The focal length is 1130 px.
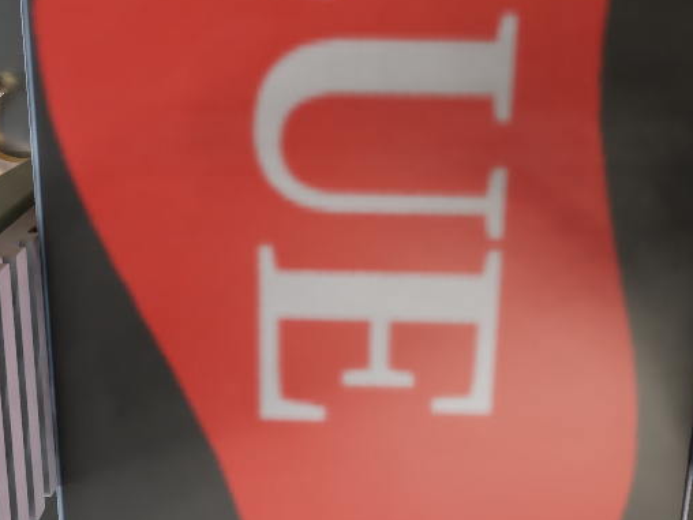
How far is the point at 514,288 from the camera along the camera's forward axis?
0.087 metres

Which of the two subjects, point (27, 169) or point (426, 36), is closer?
point (426, 36)

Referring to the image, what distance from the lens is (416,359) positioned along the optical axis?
0.089 meters

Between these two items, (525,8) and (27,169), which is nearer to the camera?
(525,8)

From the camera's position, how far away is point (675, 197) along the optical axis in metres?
0.085

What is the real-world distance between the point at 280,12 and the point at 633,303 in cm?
3.5

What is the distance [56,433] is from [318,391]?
2.2 centimetres

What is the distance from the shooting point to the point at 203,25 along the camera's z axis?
0.081m

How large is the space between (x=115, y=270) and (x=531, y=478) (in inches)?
1.47

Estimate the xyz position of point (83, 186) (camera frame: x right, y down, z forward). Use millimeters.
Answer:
(-20, -6, 85)

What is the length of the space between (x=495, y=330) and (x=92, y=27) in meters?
0.038

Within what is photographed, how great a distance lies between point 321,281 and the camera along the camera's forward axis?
0.285 feet

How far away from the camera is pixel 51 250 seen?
8.6 centimetres

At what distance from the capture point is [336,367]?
3.52 inches

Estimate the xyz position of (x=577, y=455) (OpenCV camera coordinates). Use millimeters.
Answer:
(19, 16, 92)

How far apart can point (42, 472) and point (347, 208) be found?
0.108ft

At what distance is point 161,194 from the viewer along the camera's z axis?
8.5cm

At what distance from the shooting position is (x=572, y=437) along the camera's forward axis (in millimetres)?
91

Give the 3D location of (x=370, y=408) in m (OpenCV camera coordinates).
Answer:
(0.002, 0.012, 0.090)

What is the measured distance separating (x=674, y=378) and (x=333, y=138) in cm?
3.3
